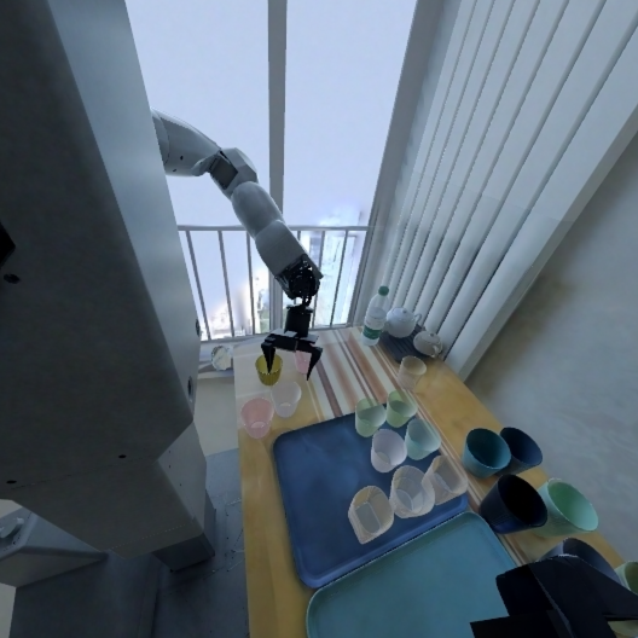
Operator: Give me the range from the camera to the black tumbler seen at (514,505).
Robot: The black tumbler seen at (514,505) sits about 518 mm away.
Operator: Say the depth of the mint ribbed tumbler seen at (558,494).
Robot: Maybe 513 mm.
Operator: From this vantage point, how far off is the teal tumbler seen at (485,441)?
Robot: Approximately 582 mm.
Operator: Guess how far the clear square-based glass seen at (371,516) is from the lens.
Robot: Somewhere near 507 mm.
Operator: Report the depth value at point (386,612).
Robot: 424 mm from the camera.
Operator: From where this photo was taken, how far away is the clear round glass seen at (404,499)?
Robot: 536 mm, roughly.
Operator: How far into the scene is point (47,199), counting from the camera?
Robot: The camera is 152 mm from point (47,199).
